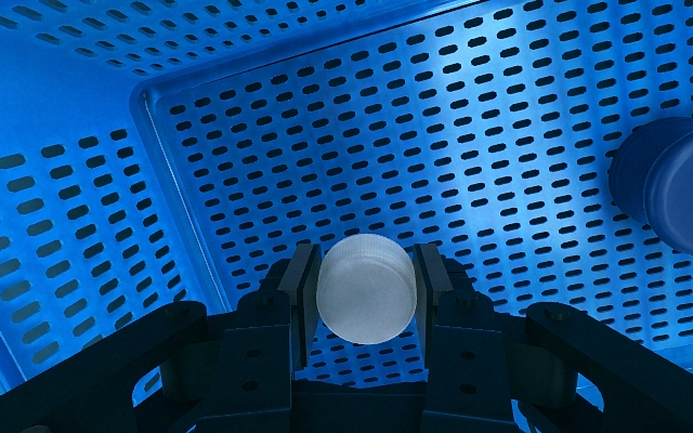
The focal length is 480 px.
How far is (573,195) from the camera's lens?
8.41 inches

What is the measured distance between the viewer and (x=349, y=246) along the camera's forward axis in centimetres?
14.2

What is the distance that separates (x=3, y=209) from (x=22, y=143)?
0.024 meters

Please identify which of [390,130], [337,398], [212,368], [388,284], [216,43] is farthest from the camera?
[390,130]

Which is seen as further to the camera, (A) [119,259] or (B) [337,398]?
(A) [119,259]

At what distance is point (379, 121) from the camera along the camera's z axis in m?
0.214

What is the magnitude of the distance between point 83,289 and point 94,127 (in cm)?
6.4

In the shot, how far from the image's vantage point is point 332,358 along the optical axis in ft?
0.816

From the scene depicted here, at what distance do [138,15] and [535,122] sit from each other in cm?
15.8

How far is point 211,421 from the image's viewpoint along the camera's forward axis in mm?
62

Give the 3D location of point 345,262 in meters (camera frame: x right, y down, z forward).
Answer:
(0.000, 0.013, 0.135)

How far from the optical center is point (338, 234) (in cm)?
22.6

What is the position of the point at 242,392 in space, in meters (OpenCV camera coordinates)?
(-0.016, 0.026, 0.071)

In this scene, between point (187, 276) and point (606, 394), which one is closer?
point (606, 394)

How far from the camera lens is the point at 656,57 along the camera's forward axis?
0.195m

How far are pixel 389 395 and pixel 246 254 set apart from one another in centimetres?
16.4

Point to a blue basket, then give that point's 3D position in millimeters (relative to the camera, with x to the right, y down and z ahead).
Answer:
(36, 80), at (-105, -46, 162)

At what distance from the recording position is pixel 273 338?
8.6 centimetres
